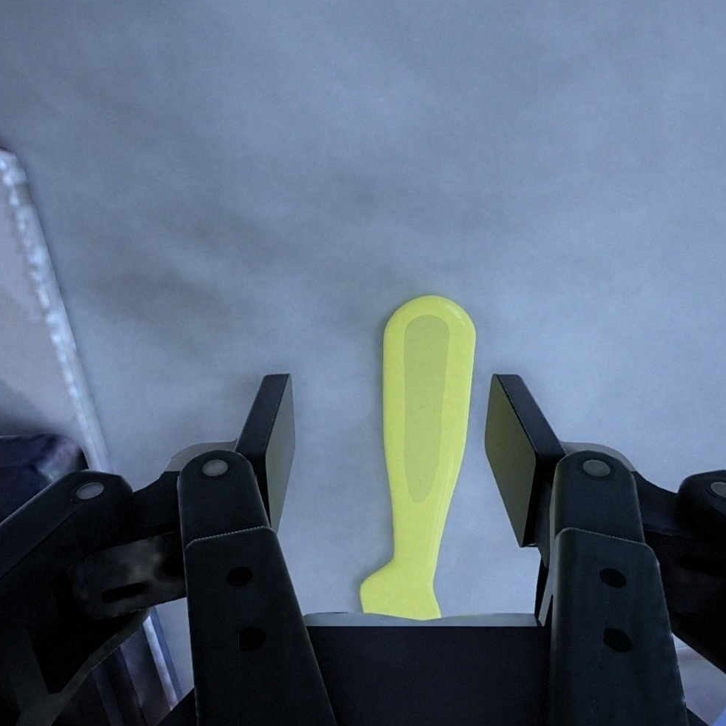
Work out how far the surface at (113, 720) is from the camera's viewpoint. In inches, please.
7.2 inches

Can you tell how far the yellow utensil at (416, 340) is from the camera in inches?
5.4 inches

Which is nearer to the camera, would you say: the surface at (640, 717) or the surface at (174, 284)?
the surface at (640, 717)

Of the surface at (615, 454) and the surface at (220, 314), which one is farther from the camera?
the surface at (220, 314)

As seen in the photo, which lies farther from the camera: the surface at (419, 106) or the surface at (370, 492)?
the surface at (370, 492)

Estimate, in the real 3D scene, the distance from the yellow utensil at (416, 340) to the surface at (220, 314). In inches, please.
2.0 inches

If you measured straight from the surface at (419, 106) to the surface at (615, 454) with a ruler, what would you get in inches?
3.2 inches

